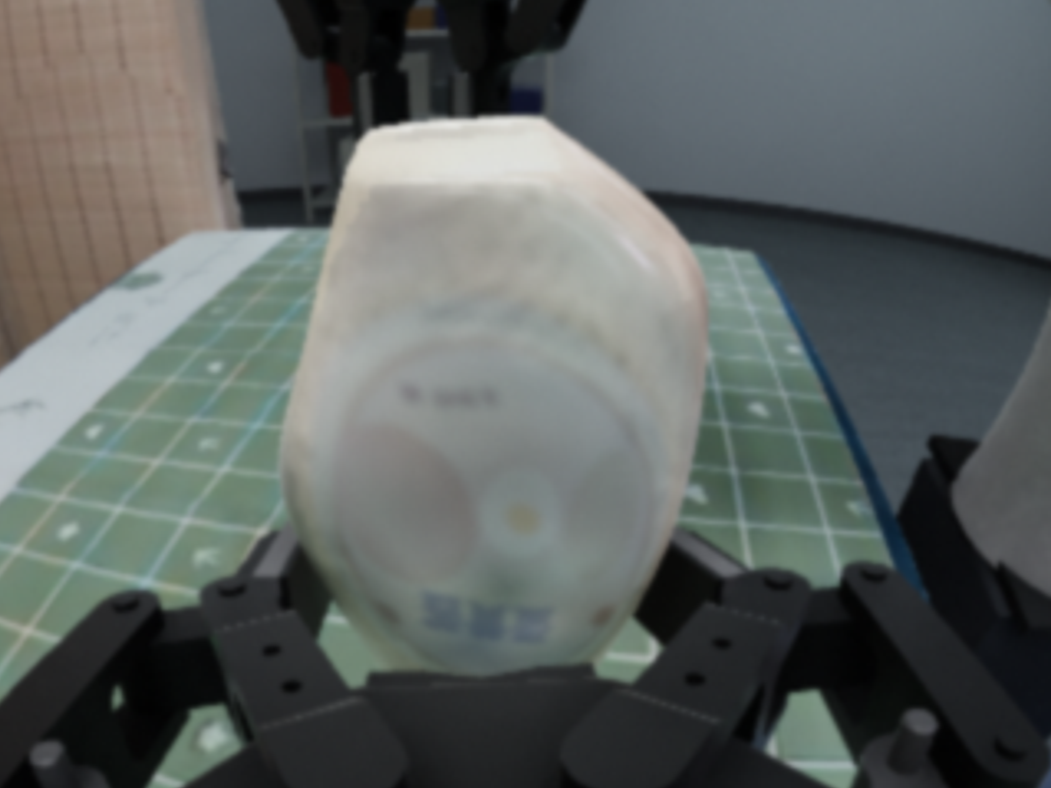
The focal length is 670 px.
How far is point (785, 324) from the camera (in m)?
0.529
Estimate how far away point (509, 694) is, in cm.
8.2
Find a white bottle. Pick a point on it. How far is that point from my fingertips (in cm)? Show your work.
Where the fingertips would meet: at (476, 542), depth ~ 15.4 cm
White bottle: at (482, 370), depth ~ 9.2 cm
Forward = object depth - fingertip depth = 9.2 - 15.4 = -6.2 cm
Right of the fingertips ~ 0.1 cm
Down from the fingertips ~ -3.1 cm
Straight-line distance = sqrt(forward**2 + right**2 + down**2) = sqrt((-6.2)**2 + 0.1**2 + (-3.1)**2) = 6.9 cm
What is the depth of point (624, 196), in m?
0.088
